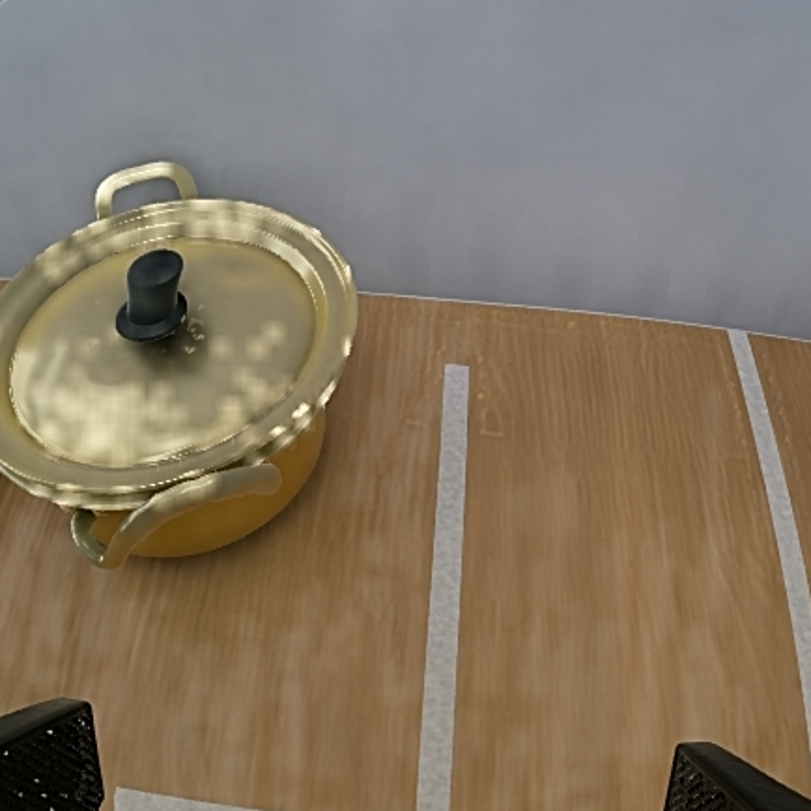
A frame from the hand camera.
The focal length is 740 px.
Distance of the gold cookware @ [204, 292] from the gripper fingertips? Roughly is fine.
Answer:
About 22 cm
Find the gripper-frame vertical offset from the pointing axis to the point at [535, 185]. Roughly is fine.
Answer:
Up 16 cm
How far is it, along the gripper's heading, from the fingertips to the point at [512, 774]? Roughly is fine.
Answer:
About 13 cm
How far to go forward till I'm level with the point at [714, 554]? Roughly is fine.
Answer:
About 20 cm
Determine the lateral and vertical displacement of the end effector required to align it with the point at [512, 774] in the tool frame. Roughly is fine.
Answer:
Right 3 cm / down 8 cm
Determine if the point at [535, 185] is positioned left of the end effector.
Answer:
No
